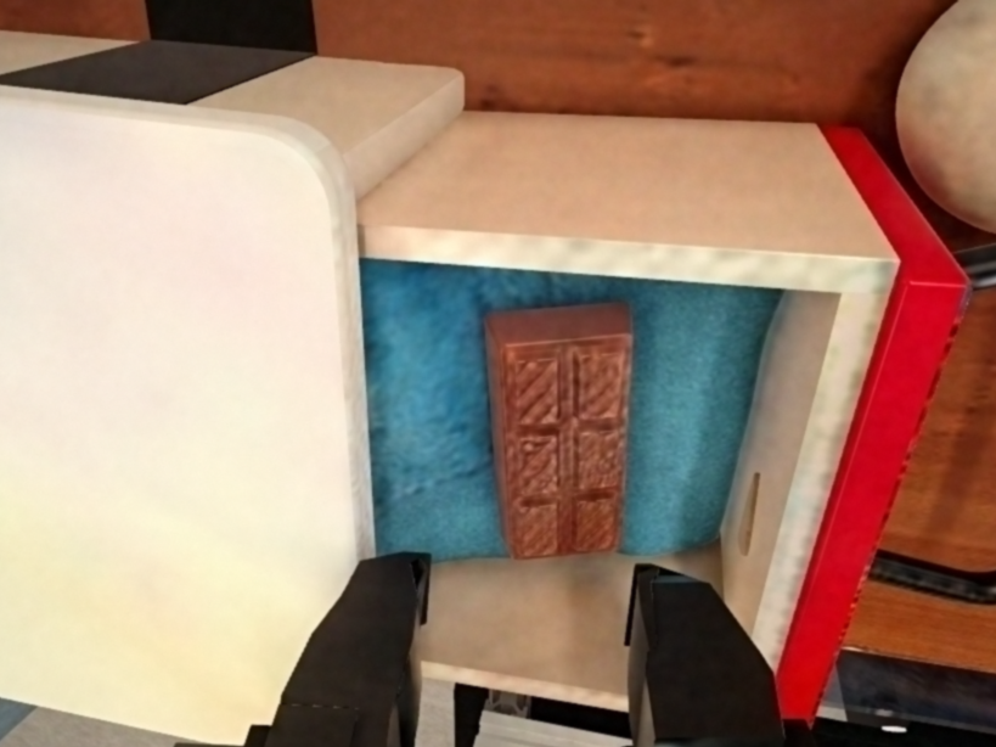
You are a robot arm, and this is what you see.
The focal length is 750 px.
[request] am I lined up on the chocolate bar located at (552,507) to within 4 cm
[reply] Yes.
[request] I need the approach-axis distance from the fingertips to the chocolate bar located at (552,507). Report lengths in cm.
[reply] 3.5 cm.
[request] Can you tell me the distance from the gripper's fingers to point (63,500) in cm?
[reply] 9.0 cm.
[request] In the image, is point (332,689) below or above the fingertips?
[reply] Below.
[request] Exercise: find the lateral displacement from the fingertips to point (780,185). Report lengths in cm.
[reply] 4.5 cm right.
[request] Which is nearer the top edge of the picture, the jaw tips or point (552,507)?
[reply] Point (552,507).
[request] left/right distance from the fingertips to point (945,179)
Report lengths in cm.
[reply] 8.4 cm right.
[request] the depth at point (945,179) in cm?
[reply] 15.1 cm.
